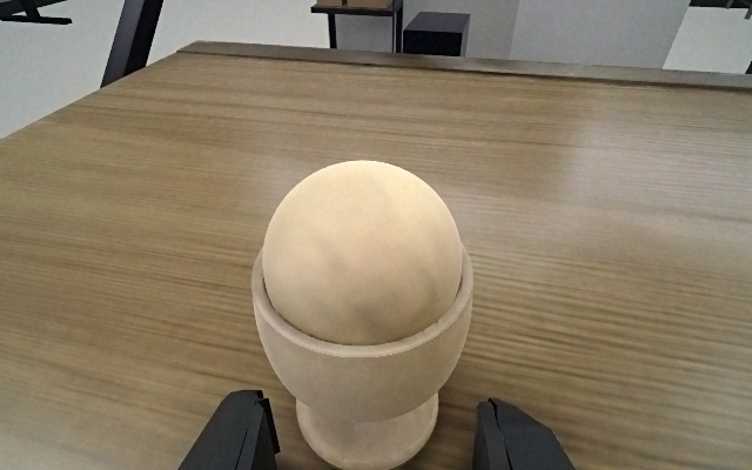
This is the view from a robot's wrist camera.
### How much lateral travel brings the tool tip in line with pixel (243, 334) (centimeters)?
Best guess: 4.6 cm left.

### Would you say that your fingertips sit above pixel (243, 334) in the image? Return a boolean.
False.

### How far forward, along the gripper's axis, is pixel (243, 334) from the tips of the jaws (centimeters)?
4.0 cm ahead.

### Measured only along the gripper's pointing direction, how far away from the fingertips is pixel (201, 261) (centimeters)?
Something like 7.7 cm.

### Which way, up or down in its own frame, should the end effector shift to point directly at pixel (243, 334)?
It's down.

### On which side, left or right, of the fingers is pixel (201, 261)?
For pixel (201, 261), it's left.

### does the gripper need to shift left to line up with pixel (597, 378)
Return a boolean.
false

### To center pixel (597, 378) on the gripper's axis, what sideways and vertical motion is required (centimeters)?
The gripper should go 7.0 cm right and 1.2 cm down.

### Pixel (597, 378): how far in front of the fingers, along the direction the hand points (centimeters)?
2.2 cm from the fingertips.

